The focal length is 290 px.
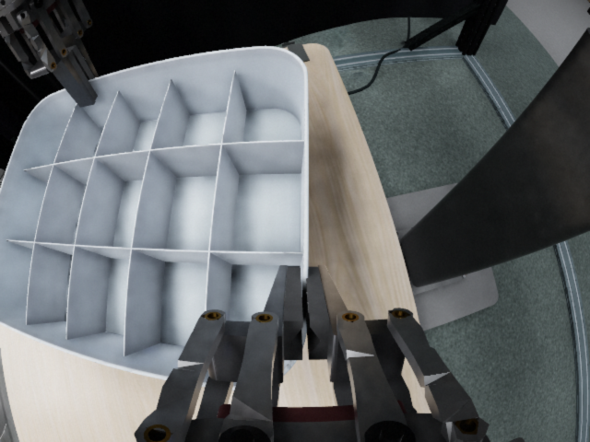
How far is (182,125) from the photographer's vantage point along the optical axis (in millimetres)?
259

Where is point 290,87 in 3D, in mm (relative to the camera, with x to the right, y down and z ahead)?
(-4, -115, 233)

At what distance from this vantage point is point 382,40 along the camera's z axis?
45.13 inches

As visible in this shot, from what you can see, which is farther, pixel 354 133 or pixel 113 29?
pixel 113 29

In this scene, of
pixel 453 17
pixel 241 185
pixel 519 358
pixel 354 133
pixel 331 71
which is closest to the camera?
pixel 241 185

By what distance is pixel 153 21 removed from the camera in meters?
0.83

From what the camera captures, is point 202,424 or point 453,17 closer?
point 202,424

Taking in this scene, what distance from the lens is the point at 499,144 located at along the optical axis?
1.030ft

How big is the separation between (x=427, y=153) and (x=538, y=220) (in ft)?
2.47

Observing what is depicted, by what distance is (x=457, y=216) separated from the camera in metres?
0.47

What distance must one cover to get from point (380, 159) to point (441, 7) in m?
1.05

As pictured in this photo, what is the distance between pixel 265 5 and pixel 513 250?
3.789ft

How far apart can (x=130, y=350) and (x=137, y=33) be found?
118.5 cm

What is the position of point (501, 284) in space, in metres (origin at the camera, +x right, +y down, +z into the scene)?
(0.691, 0.215, 0.796)

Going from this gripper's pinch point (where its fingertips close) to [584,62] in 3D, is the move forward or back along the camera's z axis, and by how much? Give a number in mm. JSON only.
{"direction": "back", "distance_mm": 25}

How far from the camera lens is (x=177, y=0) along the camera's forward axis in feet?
2.62

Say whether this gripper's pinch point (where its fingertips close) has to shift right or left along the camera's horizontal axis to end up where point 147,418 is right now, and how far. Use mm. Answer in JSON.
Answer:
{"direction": "left", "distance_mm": 36}

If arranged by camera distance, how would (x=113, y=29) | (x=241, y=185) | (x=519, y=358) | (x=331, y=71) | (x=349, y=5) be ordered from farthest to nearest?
(x=349, y=5), (x=113, y=29), (x=519, y=358), (x=331, y=71), (x=241, y=185)

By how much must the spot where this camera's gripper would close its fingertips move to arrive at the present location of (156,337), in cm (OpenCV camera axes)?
(-11.7, 5.9, 4.1)

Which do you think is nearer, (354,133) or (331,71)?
(354,133)

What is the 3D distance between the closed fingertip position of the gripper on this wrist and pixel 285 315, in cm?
5.6

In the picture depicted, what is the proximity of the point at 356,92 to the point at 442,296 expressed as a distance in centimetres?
79.9

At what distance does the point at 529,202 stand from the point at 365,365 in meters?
0.34

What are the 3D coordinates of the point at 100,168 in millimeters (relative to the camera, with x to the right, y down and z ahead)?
(-174, -47, 219)

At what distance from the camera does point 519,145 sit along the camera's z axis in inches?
10.77

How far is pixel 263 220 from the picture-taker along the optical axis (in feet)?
0.78

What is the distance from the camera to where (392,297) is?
0.26m
